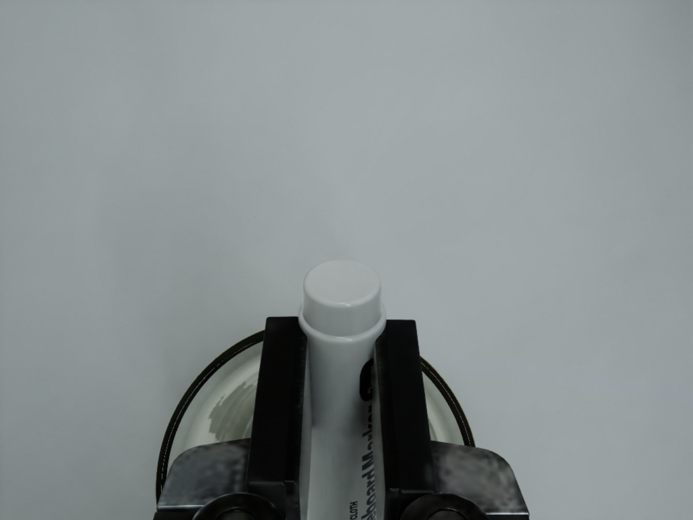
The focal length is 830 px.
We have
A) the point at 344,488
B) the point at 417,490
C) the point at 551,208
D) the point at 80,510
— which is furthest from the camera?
the point at 551,208

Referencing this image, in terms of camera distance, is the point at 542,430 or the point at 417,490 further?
the point at 542,430

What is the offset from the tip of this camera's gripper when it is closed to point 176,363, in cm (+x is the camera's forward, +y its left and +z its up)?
(19.5, 6.9, -2.5)

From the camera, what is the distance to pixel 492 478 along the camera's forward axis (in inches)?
4.52

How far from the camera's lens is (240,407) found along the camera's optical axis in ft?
1.061

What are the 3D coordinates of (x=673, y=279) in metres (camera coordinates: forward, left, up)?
(0.347, -0.137, -0.008)

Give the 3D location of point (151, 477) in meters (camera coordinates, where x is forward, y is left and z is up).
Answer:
(0.331, 0.078, -0.087)

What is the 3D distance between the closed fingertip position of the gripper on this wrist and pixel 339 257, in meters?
0.204

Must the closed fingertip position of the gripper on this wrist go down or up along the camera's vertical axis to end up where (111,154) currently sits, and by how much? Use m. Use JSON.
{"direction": "up", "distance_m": 0.063}

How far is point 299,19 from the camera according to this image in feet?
1.212

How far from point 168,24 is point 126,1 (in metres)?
0.022

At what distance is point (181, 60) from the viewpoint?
36.6cm

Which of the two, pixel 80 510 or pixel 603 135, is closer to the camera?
pixel 80 510

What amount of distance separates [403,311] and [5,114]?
192mm

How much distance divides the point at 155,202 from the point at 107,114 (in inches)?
1.79

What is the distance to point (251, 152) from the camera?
35.7 centimetres

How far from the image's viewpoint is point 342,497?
0.503 ft

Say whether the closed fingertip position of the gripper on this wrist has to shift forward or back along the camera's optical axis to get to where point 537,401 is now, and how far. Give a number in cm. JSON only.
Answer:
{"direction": "forward", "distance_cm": 19.2}

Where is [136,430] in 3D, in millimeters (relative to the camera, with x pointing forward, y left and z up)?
(334, 85, -69)

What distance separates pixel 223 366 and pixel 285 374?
13.2cm

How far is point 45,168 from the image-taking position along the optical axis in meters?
0.356

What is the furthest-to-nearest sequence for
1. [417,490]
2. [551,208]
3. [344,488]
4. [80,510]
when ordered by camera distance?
[551,208], [80,510], [344,488], [417,490]

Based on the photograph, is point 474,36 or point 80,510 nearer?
point 80,510

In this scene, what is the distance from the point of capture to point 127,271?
34.7cm

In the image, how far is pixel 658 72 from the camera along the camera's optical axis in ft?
1.197

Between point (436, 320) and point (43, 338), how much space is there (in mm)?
162

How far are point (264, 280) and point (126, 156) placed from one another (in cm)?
8.1
